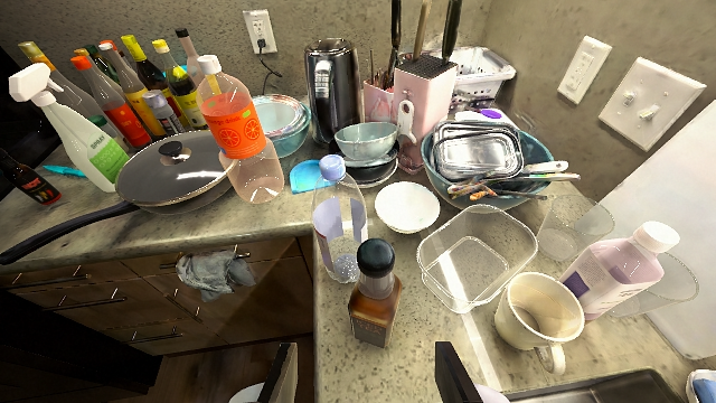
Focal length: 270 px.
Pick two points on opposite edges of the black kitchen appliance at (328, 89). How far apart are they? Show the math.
Physical size ≈ 13.3 cm
Edges: (307, 92), (359, 87)
Size in the image = √((359 − 307)² + (92 − 87)²) = 52 px
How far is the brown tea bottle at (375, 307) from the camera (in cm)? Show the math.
Physical size ≈ 6.0 cm
Edges: (349, 301), (397, 312)
Size in the image = √((397 − 349)² + (312 − 301)²) = 49 px
Distance = focal length × physical size / size in the image = 270 × 6.0 / 49 = 33.1 cm
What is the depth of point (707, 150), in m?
0.367
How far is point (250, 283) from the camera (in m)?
0.715
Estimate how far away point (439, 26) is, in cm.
89.3
